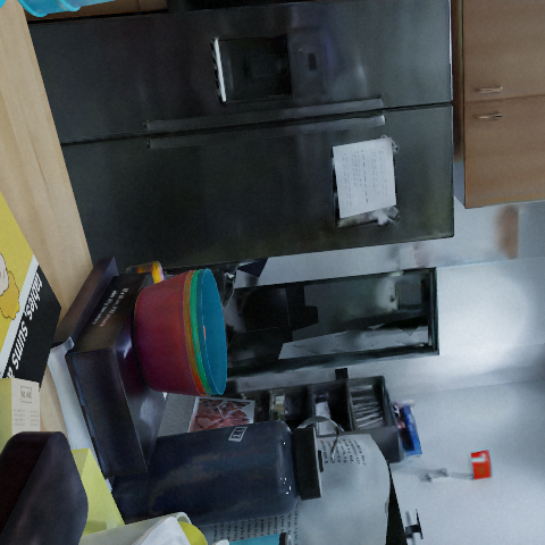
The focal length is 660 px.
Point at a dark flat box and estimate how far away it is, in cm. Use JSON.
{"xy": [106, 405], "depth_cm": 56.2}
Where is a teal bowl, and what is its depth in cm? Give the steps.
Location: (216, 337)
Opposite edges: (204, 269), (218, 393)
Size in the image = √((218 - 204)² + (393 - 269)²) = 125 px
Actual size ≈ 12.5 cm
Distance = focal length · actual size / size in the image = 660 · 12.5 / 125 = 66.0 cm
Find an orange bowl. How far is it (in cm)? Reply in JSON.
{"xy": [190, 358], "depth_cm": 59.0}
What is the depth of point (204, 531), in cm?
65.7
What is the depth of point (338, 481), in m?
0.714
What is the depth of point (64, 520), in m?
0.104
